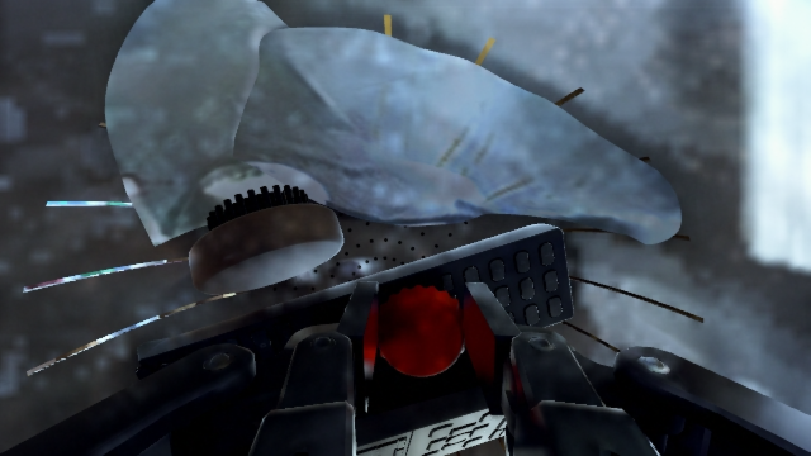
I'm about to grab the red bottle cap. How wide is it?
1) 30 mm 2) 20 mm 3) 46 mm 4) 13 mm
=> 1
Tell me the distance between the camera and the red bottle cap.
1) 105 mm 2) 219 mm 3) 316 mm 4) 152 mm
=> 1
